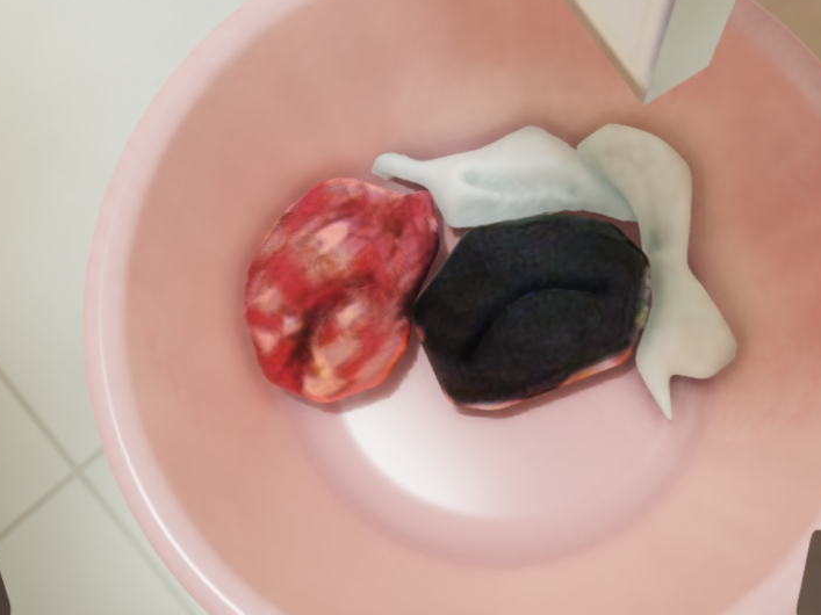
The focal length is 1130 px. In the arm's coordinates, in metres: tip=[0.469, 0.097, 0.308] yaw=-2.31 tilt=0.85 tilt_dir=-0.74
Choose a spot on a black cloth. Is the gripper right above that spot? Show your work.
Black cloth: pixel (520, 338)
Spot straight below the gripper: (467, 595)
Gap right in the image ≈ 0.023 m
Gap up in the image ≈ 0.106 m
Image right, in the arm's axes = (cos(yaw), sin(yaw)) = (cos(-2.31), sin(-2.31)) = (-0.674, -0.739)
Image up, in the arm's axes = (-sin(yaw), cos(yaw)) = (0.739, -0.674)
Move = gap right · image right + gap up · image up = 0.023 · (-0.674, -0.739) + 0.106 · (0.739, -0.674) = (0.063, -0.088) m
Goal = tip + move = (0.469, 0.097) + (0.063, -0.088) = (0.532, 0.009) m
Distance to move = √(0.063² + (-0.088)²) = 0.108 m
Lined up (within 0.02 m)? 0.108 ≥ 0.02, so no
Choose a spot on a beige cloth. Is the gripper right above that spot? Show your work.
Beige cloth: pixel (695, 324)
Spot straight below the gripper: (467, 595)
Gap right in the image ≈ 0.100 m
Gap up in the image ≈ 0.114 m
Image right, in the arm's axes = (cos(yaw), sin(yaw)) = (cos(-2.31), sin(-2.31)) = (-0.674, -0.739)
Image up, in the arm's axes = (-sin(yaw), cos(yaw)) = (0.739, -0.674)
Move = gap right · image right + gap up · image up = 0.100 · (-0.674, -0.739) + 0.114 · (0.739, -0.674) = (0.017, -0.151) m
Goal = tip + move = (0.469, 0.097) + (0.017, -0.151) = (0.486, -0.054) m
Distance to move = √(0.017² + (-0.151)²) = 0.152 m
Lined up (within 0.02 m)? 0.152 ≥ 0.02, so no
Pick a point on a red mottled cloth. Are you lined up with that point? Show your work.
Red mottled cloth: pixel (314, 340)
Spot straight below the gripper: (467, 595)
Gap right in the image ≈ -0.066 m
Gap up in the image ≈ 0.105 m
Image right, in the arm's axes = (cos(yaw), sin(yaw)) = (cos(-2.31), sin(-2.31)) = (-0.674, -0.739)
Image up, in the arm's axes = (-sin(yaw), cos(yaw)) = (0.739, -0.674)
Move = gap right · image right + gap up · image up = -0.066 · (-0.674, -0.739) + 0.105 · (0.739, -0.674) = (0.122, -0.022) m
Goal = tip + move = (0.469, 0.097) + (0.122, -0.022) = (0.591, 0.075) m
Distance to move = √(0.122² + (-0.022)²) = 0.124 m
Lined up (within 0.02 m)? 0.124 ≥ 0.02, so no
